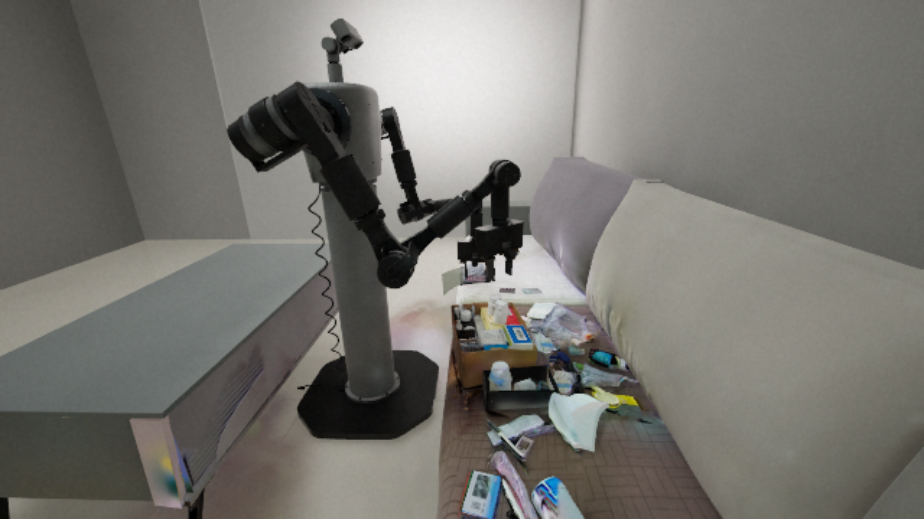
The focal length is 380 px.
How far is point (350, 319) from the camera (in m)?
1.333
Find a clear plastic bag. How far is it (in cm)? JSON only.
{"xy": [565, 329], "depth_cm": 117.2}
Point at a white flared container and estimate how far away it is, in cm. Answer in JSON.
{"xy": [575, 417], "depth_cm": 83.8}
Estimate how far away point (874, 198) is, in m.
0.771
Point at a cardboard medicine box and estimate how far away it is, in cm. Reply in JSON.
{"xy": [484, 358], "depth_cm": 95.8}
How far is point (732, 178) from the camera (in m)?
1.202
